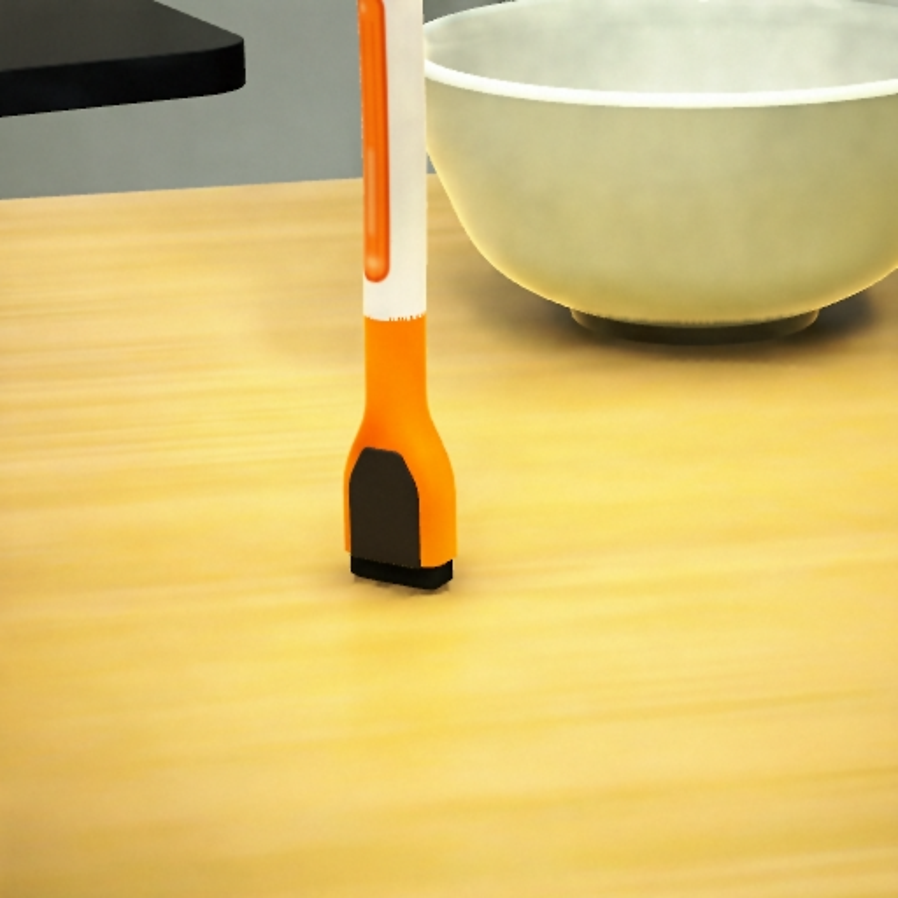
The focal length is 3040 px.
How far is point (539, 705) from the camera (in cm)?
46.4
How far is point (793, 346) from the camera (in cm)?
65.0
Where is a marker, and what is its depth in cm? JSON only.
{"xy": [381, 88], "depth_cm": 48.6}
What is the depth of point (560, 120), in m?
0.61
